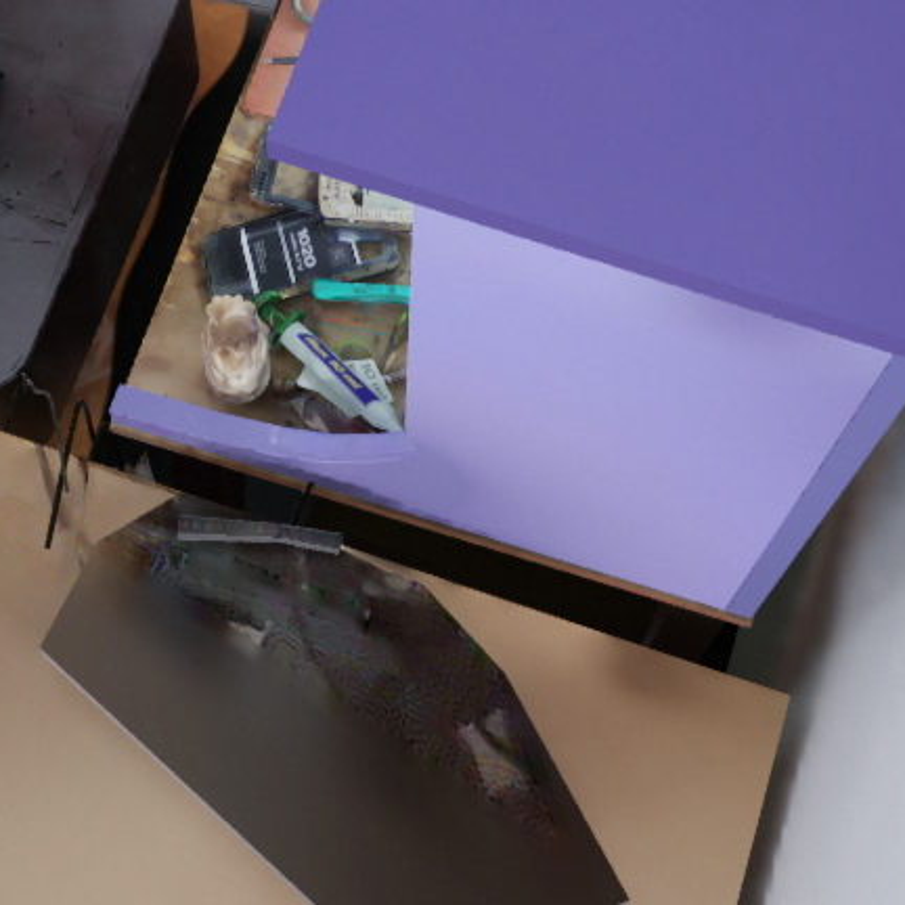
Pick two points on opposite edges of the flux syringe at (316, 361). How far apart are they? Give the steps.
Real span ≈ 12.2 cm
Edges: (257, 297), (380, 429)
Span in pixels = √((380 - 257)² + (429 - 297)²) = 180 px
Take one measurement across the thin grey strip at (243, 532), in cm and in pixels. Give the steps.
Real span ≈ 10.3 cm
Edges: (178, 526), (340, 542)
Span in pixels = √((340 - 178)² + (542 - 526)²) = 163 px
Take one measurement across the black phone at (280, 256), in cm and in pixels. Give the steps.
Real span ≈ 12.3 cm
Edges: (207, 276), (381, 230)
Span in pixels = √((381 - 207)² + (276 - 230)²) = 180 px
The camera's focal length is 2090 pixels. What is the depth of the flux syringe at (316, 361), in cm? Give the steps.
Depth = focal length · real span / span in pixels = 2090 · 12.2 / 180 = 141.7 cm
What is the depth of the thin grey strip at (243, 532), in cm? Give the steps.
Depth = focal length · real span / span in pixels = 2090 · 10.3 / 163 = 132.1 cm
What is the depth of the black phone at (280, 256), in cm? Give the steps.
Depth = focal length · real span / span in pixels = 2090 · 12.3 / 180 = 142.8 cm
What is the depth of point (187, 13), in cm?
205.6
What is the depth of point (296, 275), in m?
1.442
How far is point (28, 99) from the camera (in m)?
1.957
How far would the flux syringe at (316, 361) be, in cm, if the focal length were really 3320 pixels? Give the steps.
Depth = focal length · real span / span in pixels = 3320 · 12.2 / 180 = 225.0 cm
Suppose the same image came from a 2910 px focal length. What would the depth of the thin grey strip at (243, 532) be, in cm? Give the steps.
Depth = focal length · real span / span in pixels = 2910 · 10.3 / 163 = 183.9 cm
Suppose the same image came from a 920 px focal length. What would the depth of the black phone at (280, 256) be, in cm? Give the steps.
Depth = focal length · real span / span in pixels = 920 · 12.3 / 180 = 62.9 cm
